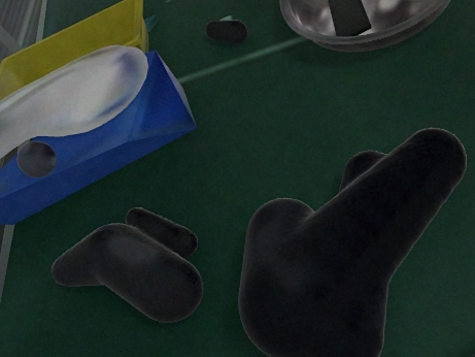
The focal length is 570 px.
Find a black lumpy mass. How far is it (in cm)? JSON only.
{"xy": [293, 259], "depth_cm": 36.5}
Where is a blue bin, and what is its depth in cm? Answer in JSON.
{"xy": [163, 105], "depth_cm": 55.9}
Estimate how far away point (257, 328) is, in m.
0.36
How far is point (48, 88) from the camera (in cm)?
58.2
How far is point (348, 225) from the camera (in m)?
0.38
